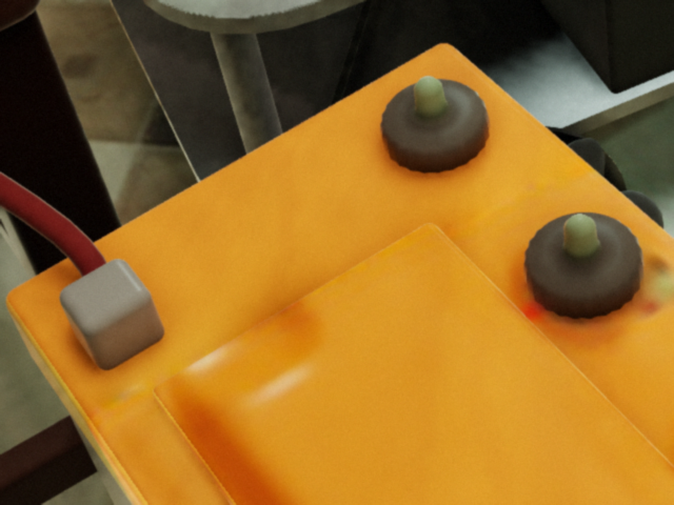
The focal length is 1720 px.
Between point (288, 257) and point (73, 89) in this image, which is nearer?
point (288, 257)

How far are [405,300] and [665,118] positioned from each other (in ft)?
1.956

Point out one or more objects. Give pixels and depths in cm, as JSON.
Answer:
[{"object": "red cable", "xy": [55, 234], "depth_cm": 53.2}]

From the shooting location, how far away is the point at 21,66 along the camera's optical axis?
61.1cm

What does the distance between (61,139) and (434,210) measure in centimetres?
16.7

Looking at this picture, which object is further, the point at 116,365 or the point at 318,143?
the point at 318,143

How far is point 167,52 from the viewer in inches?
37.68

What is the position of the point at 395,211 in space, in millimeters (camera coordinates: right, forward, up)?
(19, 548, 13)

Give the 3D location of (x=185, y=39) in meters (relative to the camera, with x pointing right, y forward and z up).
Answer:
(-0.085, 0.961, 0.119)

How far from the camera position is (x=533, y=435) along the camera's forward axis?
0.479 m

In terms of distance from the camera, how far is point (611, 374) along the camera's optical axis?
494 millimetres

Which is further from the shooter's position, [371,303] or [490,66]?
[490,66]

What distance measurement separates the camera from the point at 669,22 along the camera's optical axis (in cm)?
85.6

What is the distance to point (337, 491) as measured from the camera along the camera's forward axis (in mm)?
478

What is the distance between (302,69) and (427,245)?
41.2 centimetres

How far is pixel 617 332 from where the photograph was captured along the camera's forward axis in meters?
0.503

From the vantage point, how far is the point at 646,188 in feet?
3.416

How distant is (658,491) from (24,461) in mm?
382
